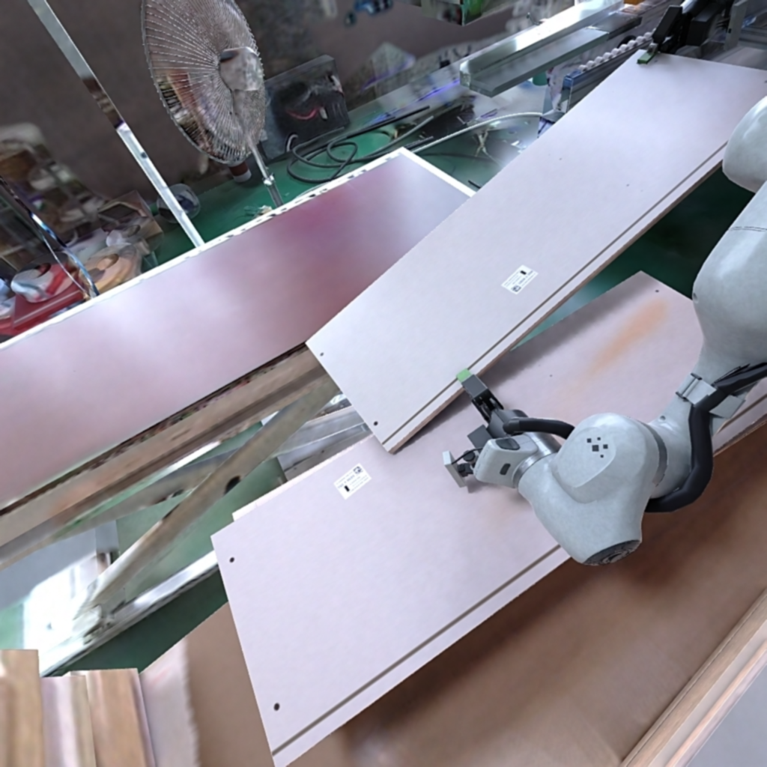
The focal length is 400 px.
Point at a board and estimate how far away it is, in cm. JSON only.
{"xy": [476, 250], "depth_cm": 84.1}
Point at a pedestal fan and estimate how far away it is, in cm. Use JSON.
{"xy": [228, 79], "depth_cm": 175.2}
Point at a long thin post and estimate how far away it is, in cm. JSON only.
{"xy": [167, 195], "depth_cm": 181.7}
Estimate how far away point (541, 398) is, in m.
0.743
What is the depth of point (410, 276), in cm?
88.0
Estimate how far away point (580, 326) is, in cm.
81.6
